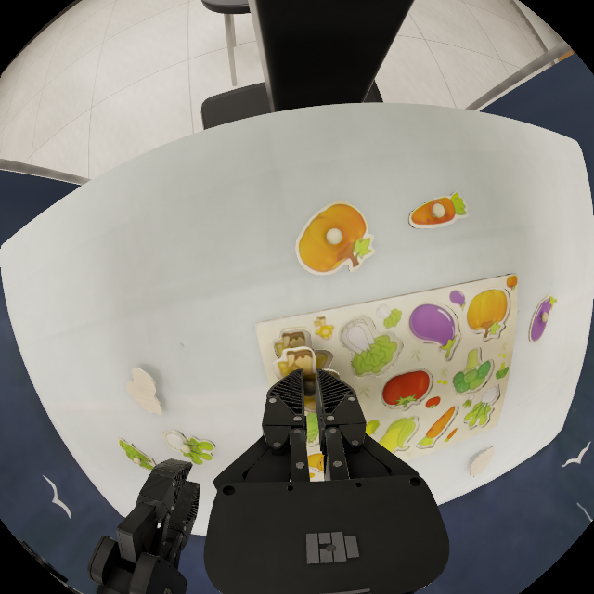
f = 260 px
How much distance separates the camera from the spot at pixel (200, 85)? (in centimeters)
79.6
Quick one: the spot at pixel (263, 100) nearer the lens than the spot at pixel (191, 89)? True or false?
True
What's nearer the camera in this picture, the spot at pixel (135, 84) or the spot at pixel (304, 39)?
spot at pixel (304, 39)
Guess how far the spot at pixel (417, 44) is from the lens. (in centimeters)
72.9
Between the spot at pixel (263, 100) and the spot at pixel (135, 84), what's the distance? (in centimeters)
86.5
